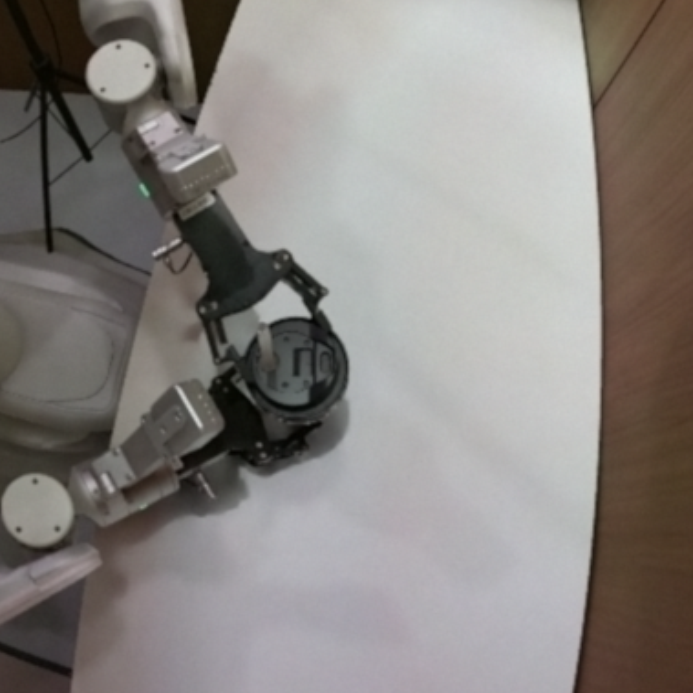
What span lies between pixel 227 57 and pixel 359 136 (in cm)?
20.9

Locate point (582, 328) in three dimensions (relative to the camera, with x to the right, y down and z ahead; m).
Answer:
(0.263, -0.016, 0.648)

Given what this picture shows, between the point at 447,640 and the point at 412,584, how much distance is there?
0.070 metres

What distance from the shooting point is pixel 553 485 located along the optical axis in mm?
601

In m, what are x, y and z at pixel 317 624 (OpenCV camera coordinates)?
(-0.028, 0.270, 0.551)

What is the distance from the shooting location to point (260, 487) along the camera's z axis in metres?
0.582

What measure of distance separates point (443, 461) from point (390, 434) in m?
0.060

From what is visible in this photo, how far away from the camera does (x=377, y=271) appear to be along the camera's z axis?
0.648 meters

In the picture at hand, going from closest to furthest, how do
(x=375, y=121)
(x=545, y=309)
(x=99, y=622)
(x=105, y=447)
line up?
1. (x=99, y=622)
2. (x=545, y=309)
3. (x=375, y=121)
4. (x=105, y=447)

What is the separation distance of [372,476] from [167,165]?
36.1 cm

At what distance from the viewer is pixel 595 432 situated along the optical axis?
61.8 centimetres

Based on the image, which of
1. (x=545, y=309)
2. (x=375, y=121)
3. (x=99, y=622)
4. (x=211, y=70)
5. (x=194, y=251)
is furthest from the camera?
(x=211, y=70)

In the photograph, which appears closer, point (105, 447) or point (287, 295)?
point (287, 295)

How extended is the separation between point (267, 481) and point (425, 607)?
0.198 m

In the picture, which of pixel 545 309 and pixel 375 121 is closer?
pixel 545 309

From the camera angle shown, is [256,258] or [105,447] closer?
[256,258]

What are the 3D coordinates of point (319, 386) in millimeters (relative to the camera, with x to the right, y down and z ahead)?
(-22, 32, 487)

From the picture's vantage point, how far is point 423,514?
58.6 cm

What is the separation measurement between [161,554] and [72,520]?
146 mm

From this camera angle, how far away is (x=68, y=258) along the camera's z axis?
1203 millimetres

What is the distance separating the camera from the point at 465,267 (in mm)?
657

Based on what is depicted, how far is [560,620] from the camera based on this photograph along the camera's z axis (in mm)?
564

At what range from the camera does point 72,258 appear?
1.206m
